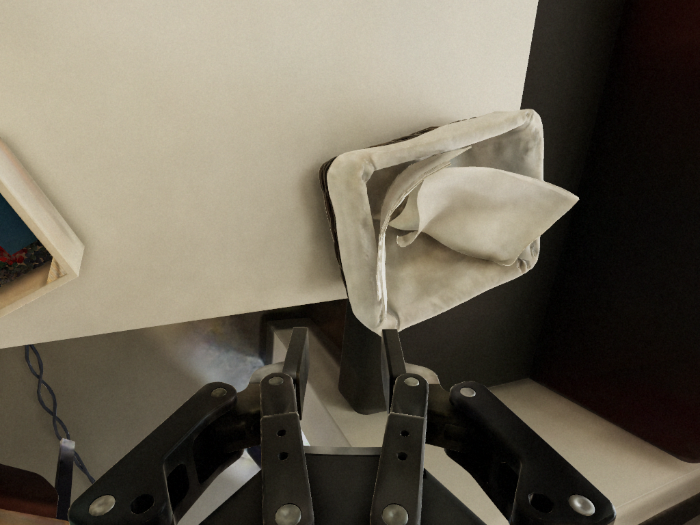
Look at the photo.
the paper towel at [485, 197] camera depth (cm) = 35.0
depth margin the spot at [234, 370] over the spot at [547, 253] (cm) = 27.3
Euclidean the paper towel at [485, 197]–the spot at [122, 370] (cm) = 102.9
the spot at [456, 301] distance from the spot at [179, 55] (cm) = 27.9
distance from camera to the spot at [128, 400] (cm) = 109.7
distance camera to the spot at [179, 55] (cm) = 29.9
